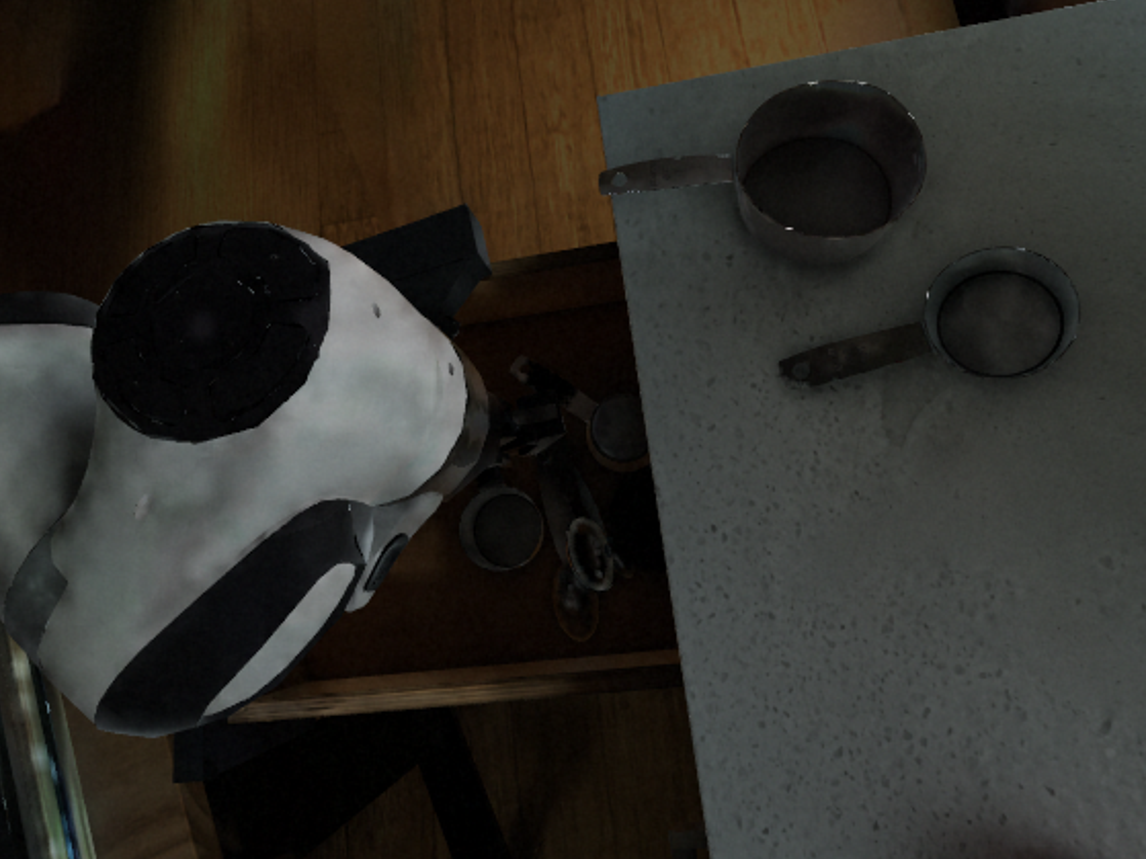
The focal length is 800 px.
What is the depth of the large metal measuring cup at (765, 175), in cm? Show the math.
True size ≈ 7.8 cm
Endpoints: (744, 126), (805, 264)
Apparent size = √((805 − 744)² + (264 − 126)²) = 151 px
Distance from the camera = focal length × true size / apparent size = 800 × 7.8 / 151 = 41.3 cm
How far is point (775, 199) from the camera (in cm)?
43.5
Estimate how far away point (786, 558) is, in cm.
39.0
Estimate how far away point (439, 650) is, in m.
0.559
